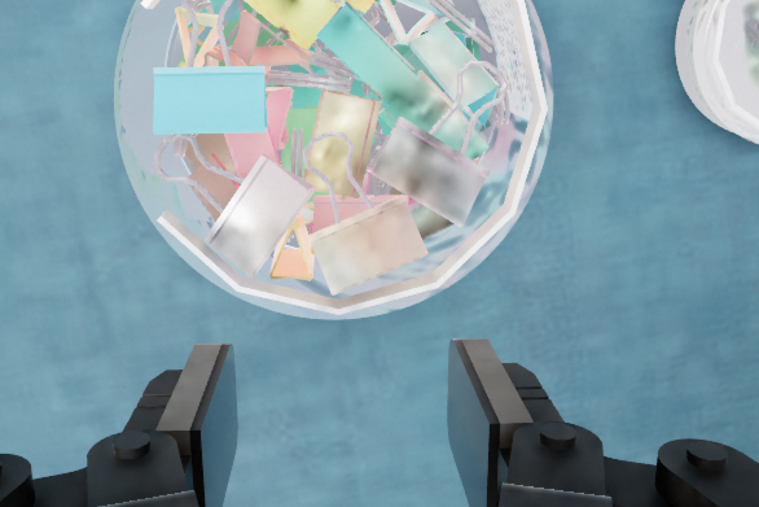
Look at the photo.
What lateral and vertical jog brings the TCP onto the line toward the binder clip @ (240,87)?
Answer: Left: 2.2 centimetres, up: 5.4 centimetres.
Tell me the horizontal and vertical moves to align the end effector with the spot at (374,248).
Answer: Right: 0.9 centimetres, up: 1.6 centimetres.
What is the separation between the fingertips and the spot at (380,91)?
Answer: Roughly 8.6 centimetres.
Which direction and how far sideways to align the fingertips with the spot at (284,34)?
Answer: Left: 1.4 centimetres.
how far forward must the claw go to be level with the binder clip @ (240,87)
Answer: Roughly 5.1 centimetres.
How far in front of the tool tip does the spot at (374,248) sit along the tool axis, ignoring sideways offset?
Answer: Roughly 4.9 centimetres.
In the tool frame, what's the up/down move from the current aim to the spot at (284,34)?
Answer: Up: 6.5 centimetres.
